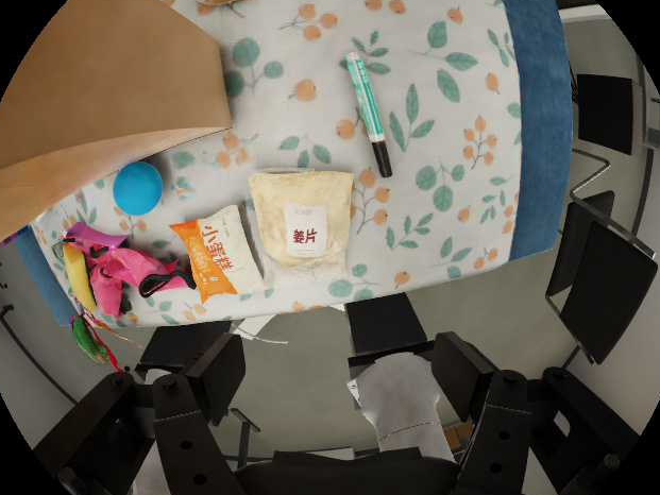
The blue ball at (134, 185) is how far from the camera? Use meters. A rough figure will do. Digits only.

0.20

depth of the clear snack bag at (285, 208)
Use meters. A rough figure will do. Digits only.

0.25

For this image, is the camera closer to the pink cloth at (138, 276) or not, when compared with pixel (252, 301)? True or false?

true

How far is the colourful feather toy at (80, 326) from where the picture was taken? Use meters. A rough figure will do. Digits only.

0.26

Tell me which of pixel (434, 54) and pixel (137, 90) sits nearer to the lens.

pixel (137, 90)

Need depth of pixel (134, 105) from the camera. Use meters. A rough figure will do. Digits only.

0.08

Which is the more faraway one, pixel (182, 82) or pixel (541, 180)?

pixel (541, 180)

